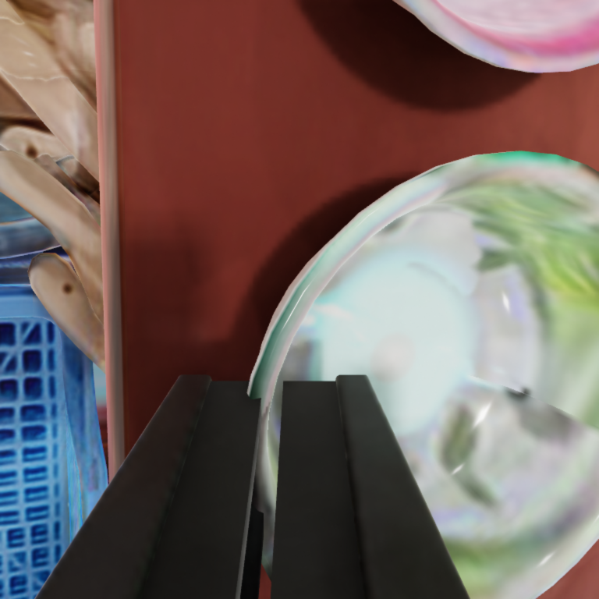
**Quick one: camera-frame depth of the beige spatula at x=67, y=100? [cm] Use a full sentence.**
The beige spatula at x=67, y=100 has a depth from the camera of 39.4 cm.

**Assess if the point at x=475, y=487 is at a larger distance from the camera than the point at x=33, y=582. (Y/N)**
N

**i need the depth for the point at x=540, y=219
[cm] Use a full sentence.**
The range from the camera to the point at x=540, y=219 is 11.1 cm.

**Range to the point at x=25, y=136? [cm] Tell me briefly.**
The depth of the point at x=25, y=136 is 44.2 cm.

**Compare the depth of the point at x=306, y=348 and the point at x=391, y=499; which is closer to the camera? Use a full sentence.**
From the camera's viewpoint, the closer of the point at x=306, y=348 and the point at x=391, y=499 is the point at x=391, y=499.

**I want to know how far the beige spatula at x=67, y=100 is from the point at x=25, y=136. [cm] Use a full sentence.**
The direct distance between the beige spatula at x=67, y=100 and the point at x=25, y=136 works out to 6.9 cm.

